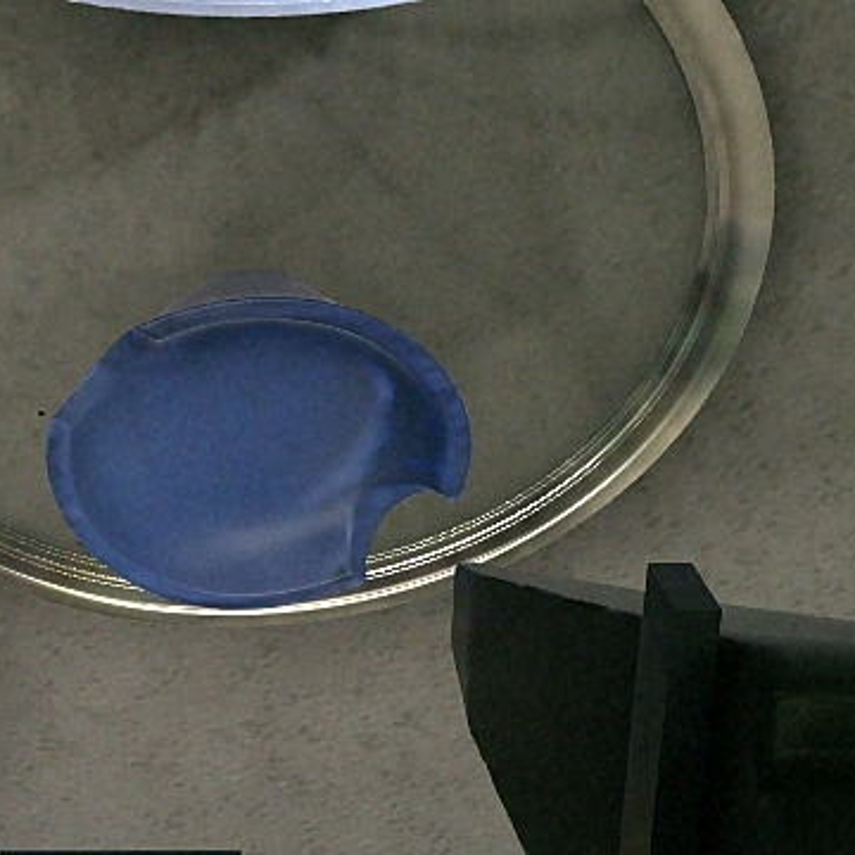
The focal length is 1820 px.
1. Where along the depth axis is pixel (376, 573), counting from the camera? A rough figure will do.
14 in
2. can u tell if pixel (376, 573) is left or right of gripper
right
